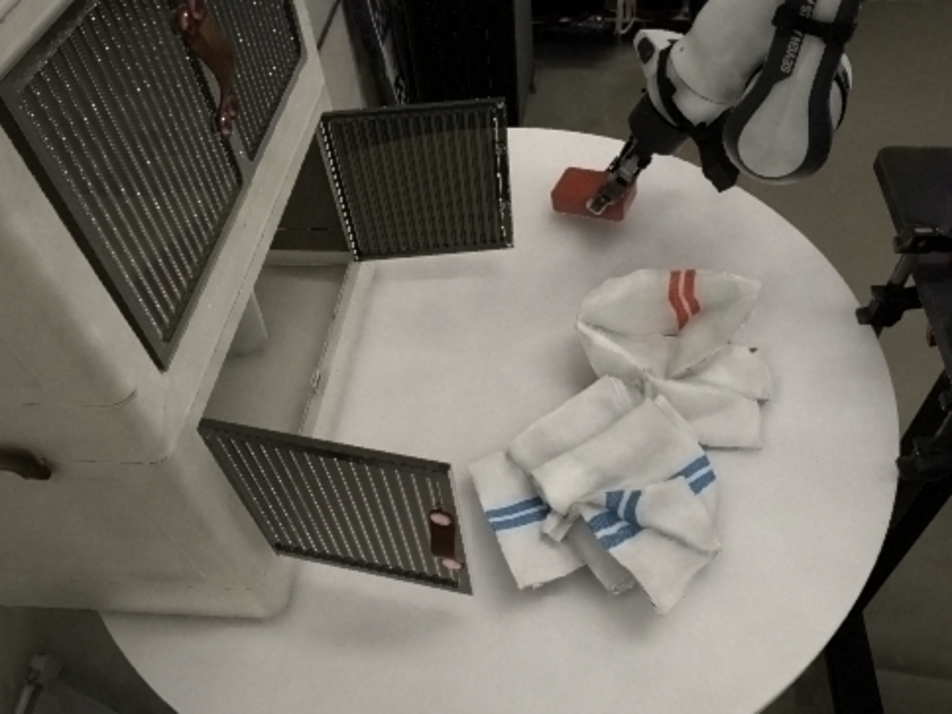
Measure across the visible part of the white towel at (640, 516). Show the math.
Real span ≈ 16.1 cm
Endpoints: (591, 438), (686, 588)
Apparent span = √((686 - 591)² + (588 - 438)²) = 178 px
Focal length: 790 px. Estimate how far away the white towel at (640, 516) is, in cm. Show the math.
Distance = focal length · real span / apparent span = 790 · 16.1 / 178 = 71.5 cm
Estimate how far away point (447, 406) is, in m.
0.867
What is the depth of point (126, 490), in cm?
55.3
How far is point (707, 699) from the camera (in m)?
0.660
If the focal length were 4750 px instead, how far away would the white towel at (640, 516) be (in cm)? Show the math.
Distance = focal length · real span / apparent span = 4750 · 16.1 / 178 = 429.6 cm
